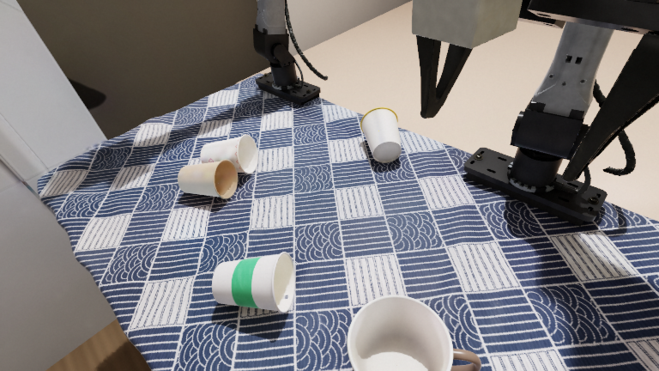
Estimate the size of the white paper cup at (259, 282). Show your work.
Actual size: about 11.1 cm
Edges: (212, 282), (294, 282)
Size in the image = 294 - 212 = 82 px
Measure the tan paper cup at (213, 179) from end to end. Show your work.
Actual size: about 10.5 cm
Edges: (177, 179), (237, 179)
Size in the image = 237 - 177 = 60 px
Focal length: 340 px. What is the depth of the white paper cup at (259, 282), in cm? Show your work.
Depth = focal length * actual size / size in the image = 340 * 11.1 / 82 = 46.0 cm
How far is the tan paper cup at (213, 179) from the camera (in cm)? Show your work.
Depth = focal length * actual size / size in the image = 340 * 10.5 / 60 = 59.5 cm
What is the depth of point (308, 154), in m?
0.71
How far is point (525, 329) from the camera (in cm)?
40.7
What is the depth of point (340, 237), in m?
0.54
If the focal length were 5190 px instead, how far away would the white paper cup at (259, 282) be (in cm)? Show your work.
Depth = focal length * actual size / size in the image = 5190 * 11.1 / 82 = 702.5 cm
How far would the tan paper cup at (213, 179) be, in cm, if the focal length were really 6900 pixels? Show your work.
Depth = focal length * actual size / size in the image = 6900 * 10.5 / 60 = 1207.5 cm
